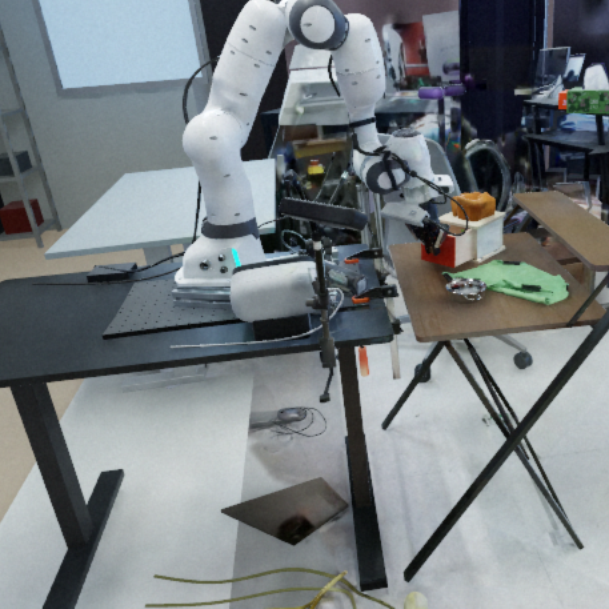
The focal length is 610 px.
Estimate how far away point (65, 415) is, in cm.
245.9
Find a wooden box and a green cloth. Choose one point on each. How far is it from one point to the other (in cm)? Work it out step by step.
Wooden box: at (483, 244), depth ≈ 175.1 cm
Green cloth: at (551, 289), depth ≈ 154.1 cm
Difference across the image ≈ 19.0 cm
Depth difference = 175.1 − 154.1 = 21.0 cm
Distance = √(difference across the image² + depth difference²) = √(19.0² + 21.0²) = 28.3 cm
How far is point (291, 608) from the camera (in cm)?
157.2
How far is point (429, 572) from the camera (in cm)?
164.9
